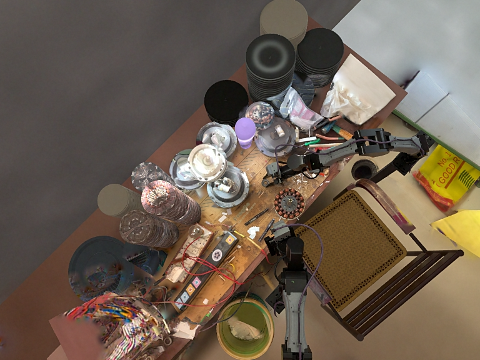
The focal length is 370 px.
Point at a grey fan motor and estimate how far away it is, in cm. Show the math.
Position in the image: (237, 192)
Endpoints: (213, 202), (246, 174)
Span in the image = √((246 − 213)² + (202 − 174)²) = 43 px
Actual span ≈ 18.4 cm
Depth = focal length × actual span ÷ span in the image = 370 × 18.4 ÷ 43 = 158.3 cm
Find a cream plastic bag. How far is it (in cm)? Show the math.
Position in the image: (350, 101)
Endpoints: (332, 81), (372, 115)
Span in the image = √((372 − 332)² + (115 − 81)²) = 52 px
Actual span ≈ 23.9 cm
Depth = focal length × actual span ÷ span in the image = 370 × 23.9 ÷ 52 = 170.1 cm
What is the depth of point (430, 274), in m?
1.362
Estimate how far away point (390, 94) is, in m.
1.657
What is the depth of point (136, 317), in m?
1.403
